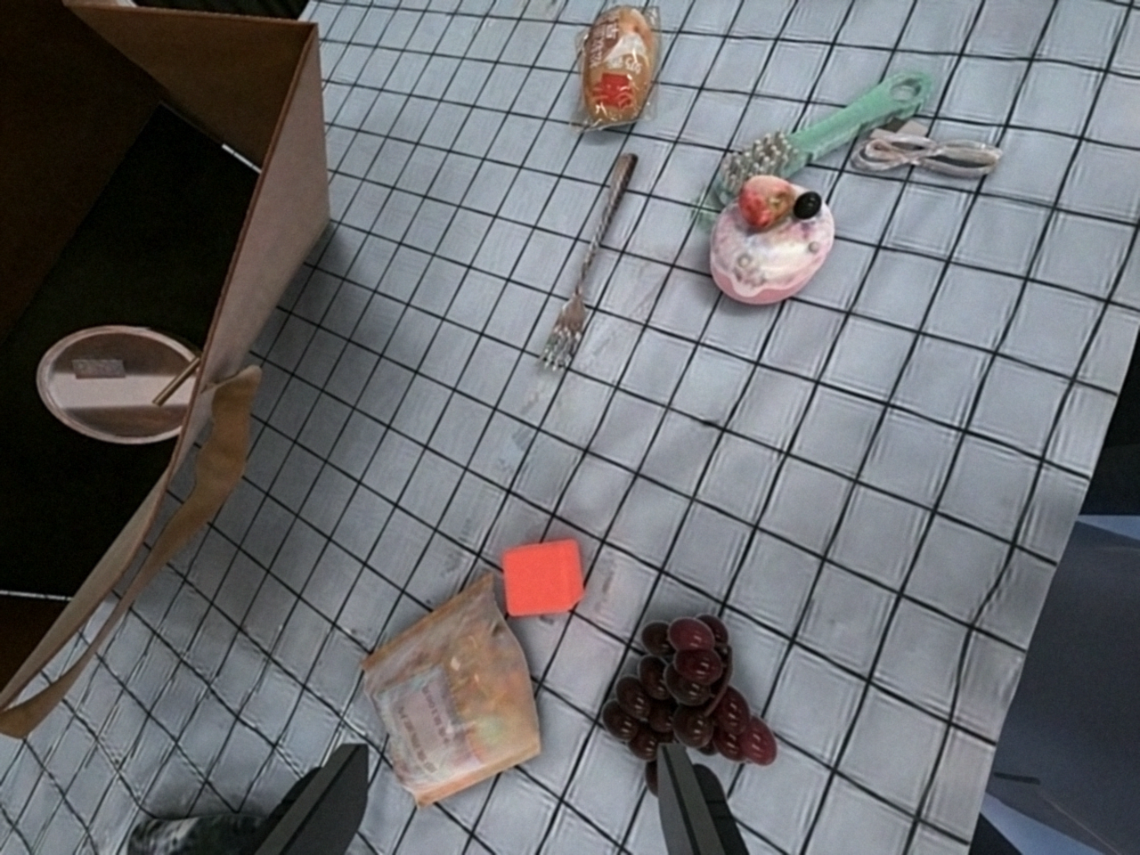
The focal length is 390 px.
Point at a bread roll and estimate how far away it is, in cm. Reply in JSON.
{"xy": [615, 76], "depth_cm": 27.4}
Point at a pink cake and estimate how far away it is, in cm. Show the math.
Location: (745, 241)
Edge pixels: (725, 207), (812, 275)
Size in pixels = √((812 - 725)² + (275 - 207)²) = 110 px
True size ≈ 6.5 cm
Distance from the camera = focal length · true size / size in pixels = 390 · 6.5 / 110 = 23.0 cm
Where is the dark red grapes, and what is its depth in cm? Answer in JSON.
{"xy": [698, 655], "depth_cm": 19.3}
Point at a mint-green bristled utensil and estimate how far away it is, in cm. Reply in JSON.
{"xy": [911, 93], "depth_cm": 25.4}
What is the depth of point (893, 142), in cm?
25.3
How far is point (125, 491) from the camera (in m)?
0.338
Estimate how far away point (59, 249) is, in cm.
28.3
